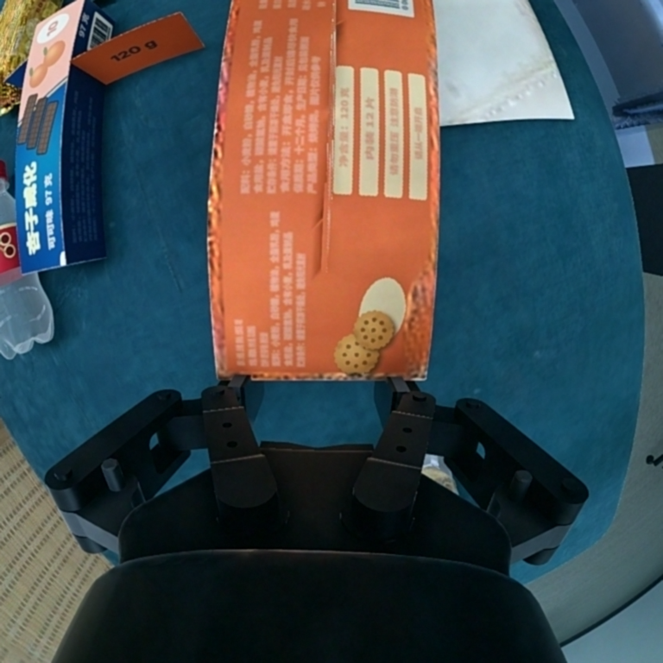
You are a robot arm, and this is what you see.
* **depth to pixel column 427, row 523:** 5.8 centimeters
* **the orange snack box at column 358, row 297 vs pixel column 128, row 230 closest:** the orange snack box at column 358, row 297
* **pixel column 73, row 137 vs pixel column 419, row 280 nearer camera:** pixel column 419, row 280
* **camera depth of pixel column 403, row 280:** 12.1 centimeters
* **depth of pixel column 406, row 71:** 10.0 centimeters
